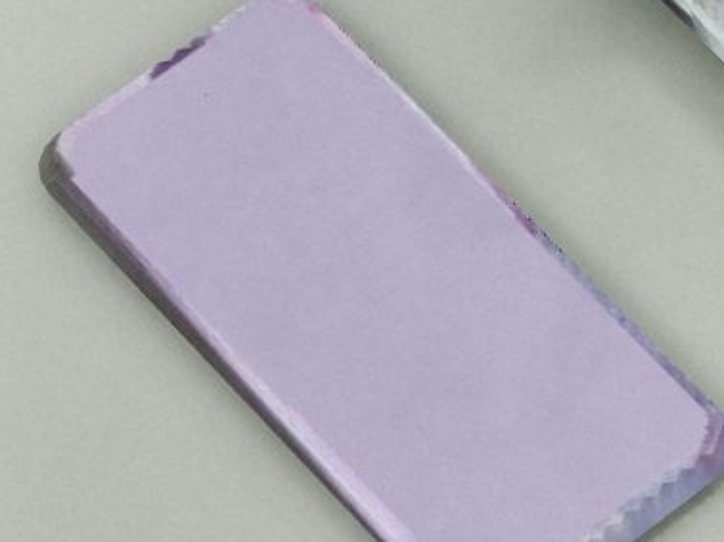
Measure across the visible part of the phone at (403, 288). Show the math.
Physical span ≈ 7.7 cm
Edge pixels: (264, 421), (505, 193)
Span in pixels = sqrt((505 - 264)^2 + (421 - 193)^2) = 332 px
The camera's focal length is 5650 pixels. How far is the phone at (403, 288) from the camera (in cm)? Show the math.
Distance from the camera = focal length * physical span / span in pixels = 5650 * 7.7 / 332 = 131.0 cm
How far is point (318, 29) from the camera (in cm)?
127.8
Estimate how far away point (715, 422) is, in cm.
122.7
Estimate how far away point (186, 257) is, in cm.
124.4
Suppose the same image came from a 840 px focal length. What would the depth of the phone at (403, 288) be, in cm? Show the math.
Distance from the camera = focal length * physical span / span in pixels = 840 * 7.7 / 332 = 19.5 cm
